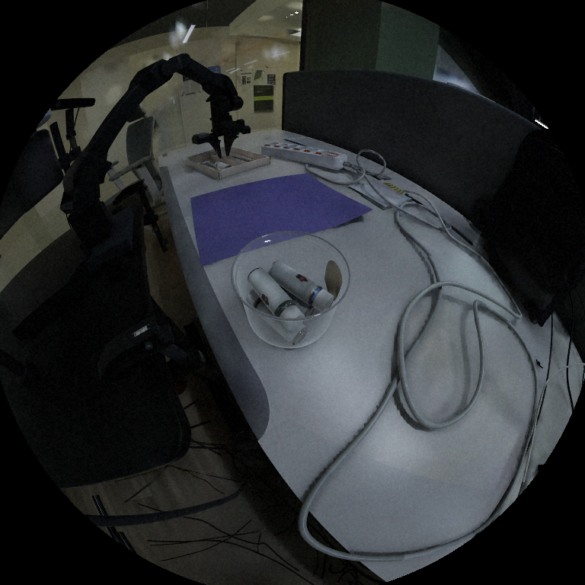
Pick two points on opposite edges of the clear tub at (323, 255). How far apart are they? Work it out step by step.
Actual size ≈ 12.6 cm
Edge pixels: (270, 233), (319, 338)
Size in pixels = √((319 - 270)² + (338 - 233)²) = 116 px
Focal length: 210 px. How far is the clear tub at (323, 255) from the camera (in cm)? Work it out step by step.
Depth = focal length · actual size / size in pixels = 210 · 12.6 / 116 = 22.8 cm
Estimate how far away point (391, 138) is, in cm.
56.4
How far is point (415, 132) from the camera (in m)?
0.47
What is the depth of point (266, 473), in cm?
61.6
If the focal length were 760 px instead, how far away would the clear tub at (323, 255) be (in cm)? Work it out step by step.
Depth = focal length · actual size / size in pixels = 760 · 12.6 / 116 = 82.6 cm
